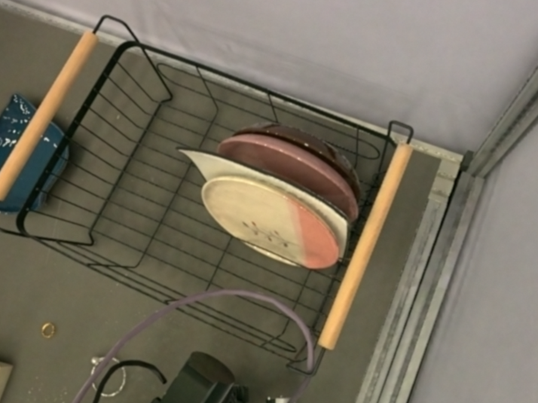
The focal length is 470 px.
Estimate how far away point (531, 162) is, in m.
0.541
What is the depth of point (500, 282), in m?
0.488
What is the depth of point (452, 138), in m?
0.771
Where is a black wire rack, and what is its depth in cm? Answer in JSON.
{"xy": [340, 301], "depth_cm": 52.1}
